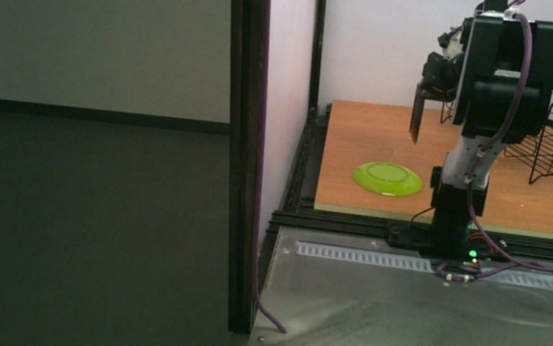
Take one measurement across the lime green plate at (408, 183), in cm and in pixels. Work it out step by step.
Real size ≈ 14.9 cm
Opposite edges: (352, 173), (421, 184)
Size in the image = √((421 - 352)² + (184 - 173)²) = 70 px
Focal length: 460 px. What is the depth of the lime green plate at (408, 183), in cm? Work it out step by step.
Distance from the camera = focal length × real size / size in the image = 460 × 14.9 / 70 = 97.9 cm
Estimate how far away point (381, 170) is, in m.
1.016
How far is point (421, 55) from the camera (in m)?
1.427
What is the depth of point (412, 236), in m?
0.800
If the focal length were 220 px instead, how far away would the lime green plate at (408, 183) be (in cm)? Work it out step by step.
Distance from the camera = focal length × real size / size in the image = 220 × 14.9 / 70 = 46.8 cm
